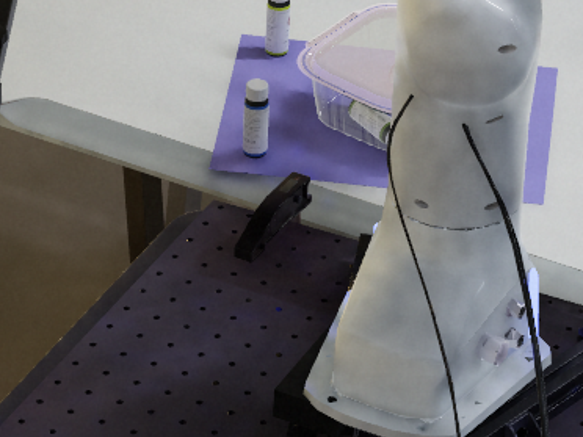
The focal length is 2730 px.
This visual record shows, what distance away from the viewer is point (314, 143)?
2.682 metres

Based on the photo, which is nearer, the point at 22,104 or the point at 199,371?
the point at 199,371

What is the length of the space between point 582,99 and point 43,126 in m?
0.547

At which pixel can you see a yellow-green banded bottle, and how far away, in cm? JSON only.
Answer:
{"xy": [282, 7], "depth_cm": 278.2}

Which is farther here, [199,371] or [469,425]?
[199,371]

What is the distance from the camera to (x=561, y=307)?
95.16 inches

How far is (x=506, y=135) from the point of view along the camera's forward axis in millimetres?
2126

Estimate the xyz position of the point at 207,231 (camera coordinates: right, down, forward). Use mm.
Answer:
(-77, 12, 2509)

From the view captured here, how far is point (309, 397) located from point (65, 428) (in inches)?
8.37

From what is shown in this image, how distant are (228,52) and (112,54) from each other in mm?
119

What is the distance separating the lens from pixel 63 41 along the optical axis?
2827 millimetres

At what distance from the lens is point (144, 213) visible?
3.676 m

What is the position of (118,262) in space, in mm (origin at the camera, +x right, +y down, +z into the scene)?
(-238, 60, 3756)

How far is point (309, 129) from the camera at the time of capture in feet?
8.870

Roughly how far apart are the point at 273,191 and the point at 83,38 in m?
0.422

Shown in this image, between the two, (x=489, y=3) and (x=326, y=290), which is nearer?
(x=489, y=3)

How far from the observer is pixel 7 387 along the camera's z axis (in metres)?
3.514

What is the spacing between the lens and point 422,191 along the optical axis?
2.160m

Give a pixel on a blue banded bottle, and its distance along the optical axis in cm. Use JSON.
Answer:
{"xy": [259, 110], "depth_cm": 262.2}
